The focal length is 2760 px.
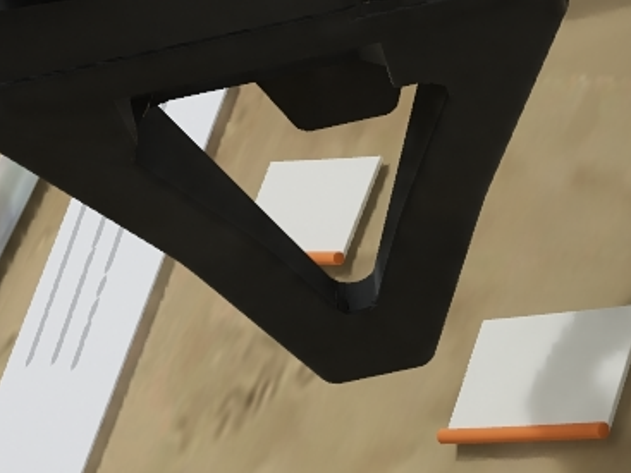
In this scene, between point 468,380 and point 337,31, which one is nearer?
point 337,31

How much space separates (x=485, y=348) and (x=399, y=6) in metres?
0.127

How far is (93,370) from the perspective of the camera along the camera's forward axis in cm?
52.6

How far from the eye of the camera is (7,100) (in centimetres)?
29.5

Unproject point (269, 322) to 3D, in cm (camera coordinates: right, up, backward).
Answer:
(-0.6, -1.1, -34.3)

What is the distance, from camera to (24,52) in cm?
29.2

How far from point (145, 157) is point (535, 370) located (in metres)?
0.102

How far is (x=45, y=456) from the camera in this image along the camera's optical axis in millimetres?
528

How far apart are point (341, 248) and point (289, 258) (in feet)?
0.414

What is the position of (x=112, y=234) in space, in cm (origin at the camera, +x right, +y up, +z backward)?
(-4.0, 0.0, -54.6)

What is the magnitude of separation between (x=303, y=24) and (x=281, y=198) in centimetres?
20.0

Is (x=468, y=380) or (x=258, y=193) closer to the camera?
(x=468, y=380)

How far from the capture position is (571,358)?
0.390 metres

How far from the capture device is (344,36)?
29.3 cm

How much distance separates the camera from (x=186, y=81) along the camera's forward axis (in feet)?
0.968

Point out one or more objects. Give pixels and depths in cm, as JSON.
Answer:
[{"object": "long white paper strip", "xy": [50, 465], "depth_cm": 52.4}]

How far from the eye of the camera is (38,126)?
0.980 feet

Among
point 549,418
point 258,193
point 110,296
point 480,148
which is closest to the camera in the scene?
point 480,148
